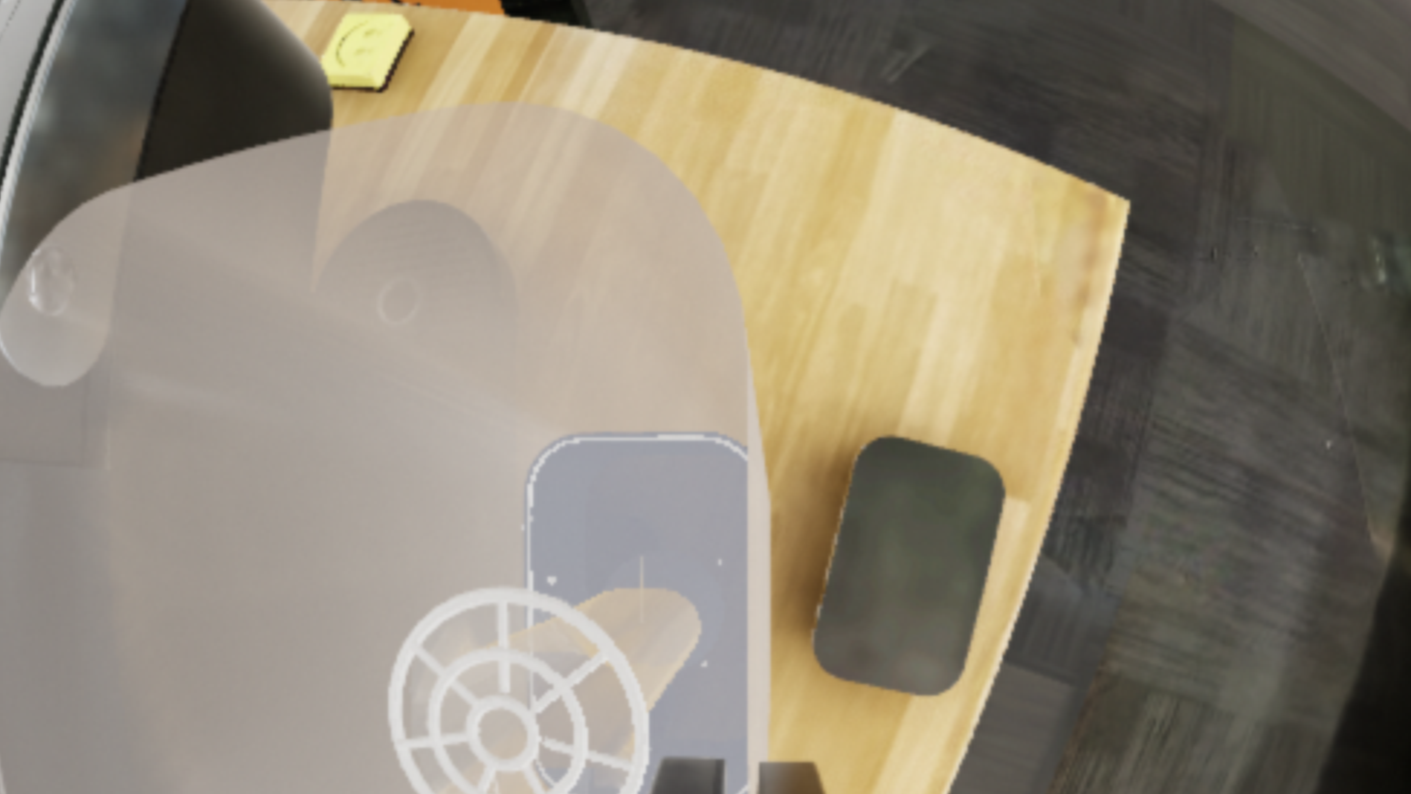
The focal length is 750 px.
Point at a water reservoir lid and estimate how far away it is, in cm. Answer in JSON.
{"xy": [876, 633], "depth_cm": 34.6}
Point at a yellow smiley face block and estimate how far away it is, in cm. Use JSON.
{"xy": [352, 68], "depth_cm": 38.2}
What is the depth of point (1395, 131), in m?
1.106
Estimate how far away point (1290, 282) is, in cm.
110.2
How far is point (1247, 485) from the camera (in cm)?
108.9
